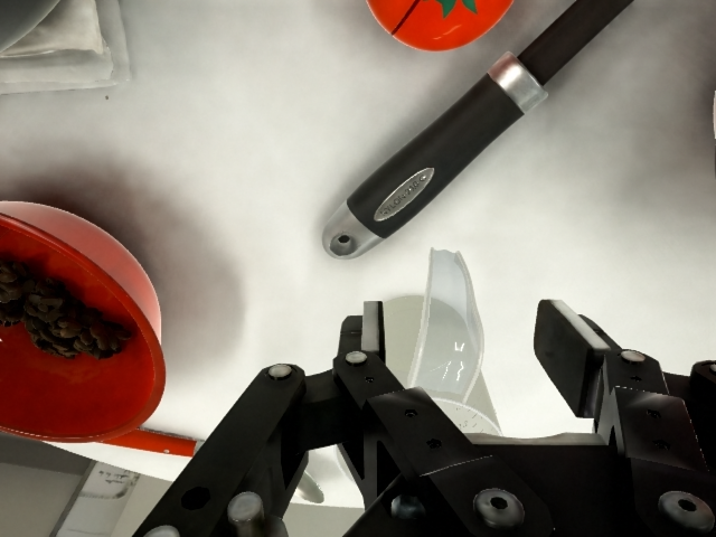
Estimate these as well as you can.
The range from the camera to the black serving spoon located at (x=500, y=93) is 7.4 inches.
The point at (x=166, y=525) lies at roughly 2.9 inches from the camera.
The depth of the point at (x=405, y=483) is 3.2 inches.
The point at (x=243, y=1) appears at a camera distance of 8.0 inches.
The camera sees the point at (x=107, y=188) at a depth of 10.1 inches.
